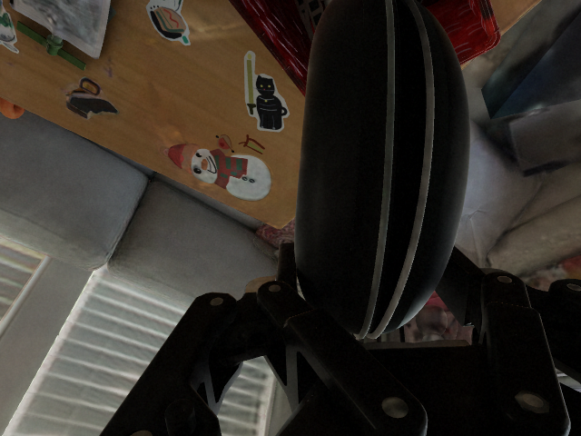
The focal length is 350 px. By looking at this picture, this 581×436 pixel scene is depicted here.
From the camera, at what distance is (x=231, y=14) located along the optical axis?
314mm

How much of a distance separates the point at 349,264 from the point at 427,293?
3.2cm

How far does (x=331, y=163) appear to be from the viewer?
115 mm

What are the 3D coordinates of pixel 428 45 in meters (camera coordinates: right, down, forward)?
(0.049, -0.062, 0.124)

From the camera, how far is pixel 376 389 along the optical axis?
69 mm

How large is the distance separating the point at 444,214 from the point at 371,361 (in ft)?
0.198

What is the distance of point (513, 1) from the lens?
0.273m

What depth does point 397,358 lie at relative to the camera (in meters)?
0.086

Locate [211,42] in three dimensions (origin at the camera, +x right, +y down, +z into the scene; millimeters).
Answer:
(-76, -171, 337)

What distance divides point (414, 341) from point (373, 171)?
1.657m

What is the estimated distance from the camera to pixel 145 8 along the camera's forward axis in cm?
32.1

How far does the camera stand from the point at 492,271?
13.0cm

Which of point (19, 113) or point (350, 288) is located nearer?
point (350, 288)

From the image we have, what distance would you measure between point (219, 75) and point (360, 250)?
31.3 centimetres

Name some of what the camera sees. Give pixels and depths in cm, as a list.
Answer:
- black case (389, 210): 11.2 cm

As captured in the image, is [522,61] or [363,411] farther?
[522,61]

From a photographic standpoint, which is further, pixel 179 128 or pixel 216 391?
pixel 179 128

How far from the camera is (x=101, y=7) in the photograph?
0.312 metres
